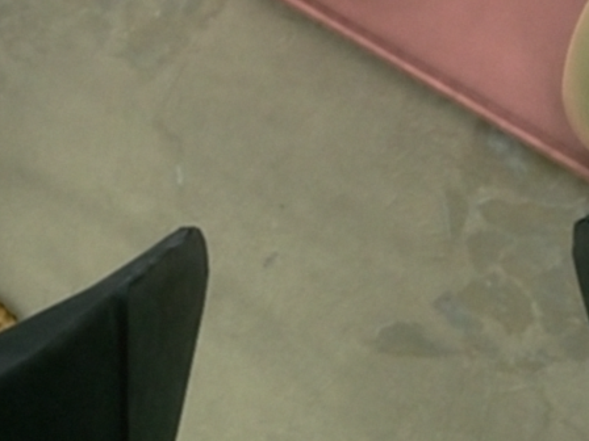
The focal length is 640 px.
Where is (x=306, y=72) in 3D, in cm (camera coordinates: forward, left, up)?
(27.4, -0.6, 6.5)

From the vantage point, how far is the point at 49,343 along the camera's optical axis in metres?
0.10

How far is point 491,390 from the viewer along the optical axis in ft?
0.84

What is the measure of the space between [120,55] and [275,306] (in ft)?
0.43

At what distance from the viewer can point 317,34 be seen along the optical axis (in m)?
0.27

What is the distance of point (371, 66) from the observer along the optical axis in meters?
0.27

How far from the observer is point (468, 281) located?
0.26 m

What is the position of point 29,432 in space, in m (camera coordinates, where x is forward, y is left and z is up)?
(0.092, 0.034, -0.026)

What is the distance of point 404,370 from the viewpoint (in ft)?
0.86

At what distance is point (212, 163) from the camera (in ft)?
0.92

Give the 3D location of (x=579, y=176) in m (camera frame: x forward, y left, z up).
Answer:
(0.253, -0.117, 0.018)

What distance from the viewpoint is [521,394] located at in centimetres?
25.5

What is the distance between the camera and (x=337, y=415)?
26.6 centimetres
